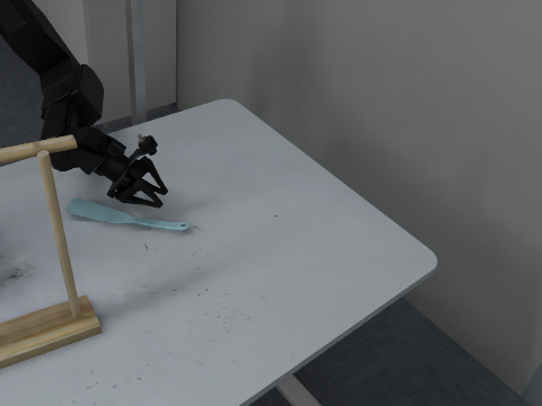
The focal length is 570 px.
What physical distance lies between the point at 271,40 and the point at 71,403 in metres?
1.681

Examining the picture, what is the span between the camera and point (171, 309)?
42.31 inches

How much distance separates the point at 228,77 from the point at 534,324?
1.614 meters

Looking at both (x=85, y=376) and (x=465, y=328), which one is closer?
(x=85, y=376)

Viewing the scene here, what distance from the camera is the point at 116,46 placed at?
2.596 m

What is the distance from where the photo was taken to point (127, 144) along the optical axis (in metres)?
1.447

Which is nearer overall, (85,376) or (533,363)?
(85,376)

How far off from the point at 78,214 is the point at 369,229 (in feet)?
2.094

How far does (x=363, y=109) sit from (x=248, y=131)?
61.0 centimetres

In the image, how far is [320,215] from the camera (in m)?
1.322

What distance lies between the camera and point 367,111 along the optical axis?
1993mm

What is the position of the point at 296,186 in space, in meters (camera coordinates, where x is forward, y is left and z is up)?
(1.395, -0.062, 0.040)

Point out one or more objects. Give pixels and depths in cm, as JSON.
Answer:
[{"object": "light blue spatula", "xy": [86, 208], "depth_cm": 123.6}]

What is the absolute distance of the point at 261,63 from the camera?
236.2 cm

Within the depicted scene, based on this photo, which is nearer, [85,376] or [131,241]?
[85,376]

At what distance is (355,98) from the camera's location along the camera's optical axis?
201.8cm

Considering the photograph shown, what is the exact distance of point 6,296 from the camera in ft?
3.477

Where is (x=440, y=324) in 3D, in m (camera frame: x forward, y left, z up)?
(2.089, -0.629, -0.449)
